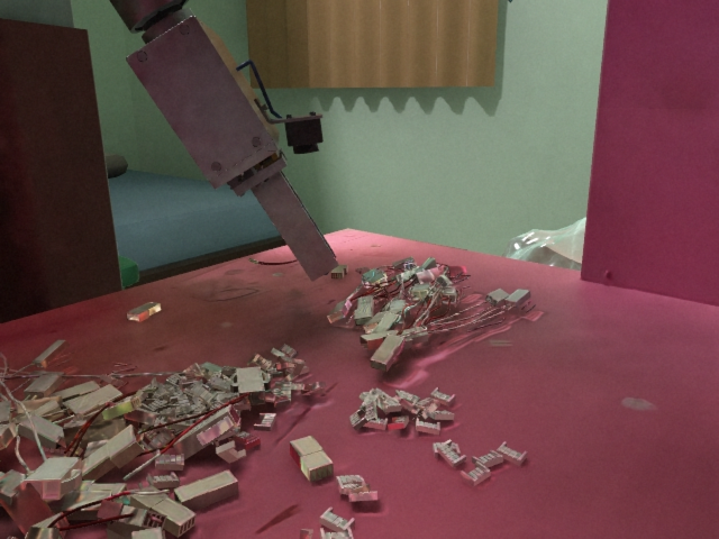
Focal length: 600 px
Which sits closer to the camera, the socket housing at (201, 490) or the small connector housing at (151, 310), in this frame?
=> socket housing
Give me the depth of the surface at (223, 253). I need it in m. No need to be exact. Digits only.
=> 2.3
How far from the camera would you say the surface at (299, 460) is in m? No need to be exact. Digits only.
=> 0.3
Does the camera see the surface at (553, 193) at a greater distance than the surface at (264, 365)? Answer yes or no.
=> Yes.
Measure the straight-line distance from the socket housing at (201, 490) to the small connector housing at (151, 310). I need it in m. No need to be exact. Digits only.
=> 0.2
